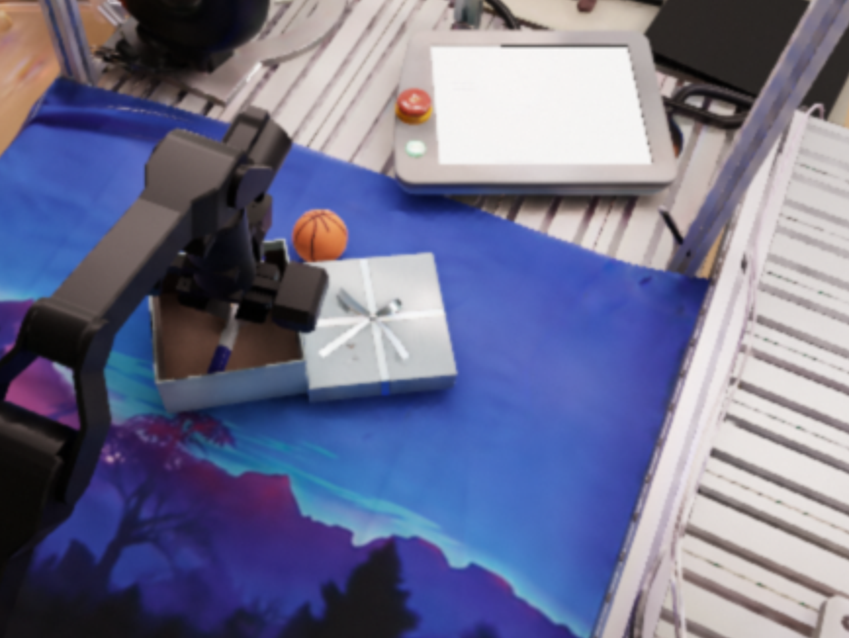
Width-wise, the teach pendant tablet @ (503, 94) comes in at thirty-two centimetres.
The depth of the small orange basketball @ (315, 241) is one hundred one centimetres.
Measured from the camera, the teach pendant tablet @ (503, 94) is one hundred fourteen centimetres away.
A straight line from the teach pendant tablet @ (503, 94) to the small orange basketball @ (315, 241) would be thirty-one centimetres long.
